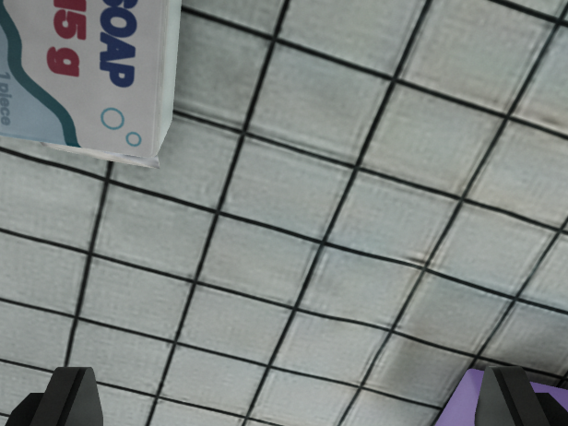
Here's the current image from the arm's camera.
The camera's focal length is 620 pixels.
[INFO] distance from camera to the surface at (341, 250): 0.27 meters.
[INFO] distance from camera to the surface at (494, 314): 0.28 meters.
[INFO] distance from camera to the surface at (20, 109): 0.20 meters.
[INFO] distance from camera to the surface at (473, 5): 0.22 meters.
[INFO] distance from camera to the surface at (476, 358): 0.30 meters.
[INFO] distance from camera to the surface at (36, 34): 0.19 meters.
